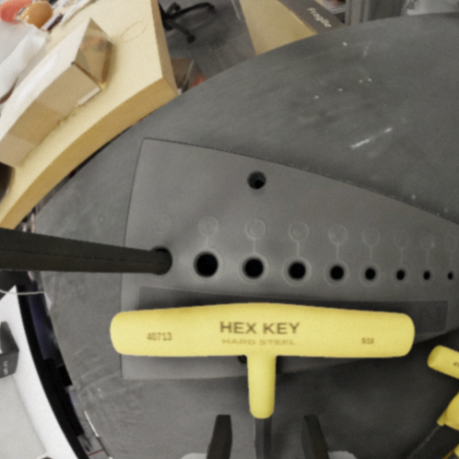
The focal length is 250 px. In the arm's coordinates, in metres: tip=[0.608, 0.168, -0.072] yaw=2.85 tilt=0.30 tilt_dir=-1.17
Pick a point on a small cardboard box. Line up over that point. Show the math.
Small cardboard box: pixel (52, 87)
Spot straight below the gripper: (272, 407)
Offset right in the picture ~ -0.177 m
Offset up in the picture ~ 0.230 m
Picture right, in the arm's axes = (cos(yaw), sin(yaw)) = (cos(2.85), sin(2.85)) = (-0.958, 0.287)
Picture up, in the arm's axes = (-sin(yaw), cos(yaw)) = (-0.287, -0.958)
Move = offset right * picture right + offset up * picture up = -0.177 * (-0.958, 0.287) + 0.230 * (-0.287, -0.958) = (0.104, -0.271) m
Goal = tip + move = (0.608, 0.168) + (0.104, -0.271) = (0.712, -0.103) m
Length of the move = sqrt(0.104**2 + (-0.271)**2) = 0.290 m
Lined up already (within 0.02 m)? 0.290 >= 0.02, so no
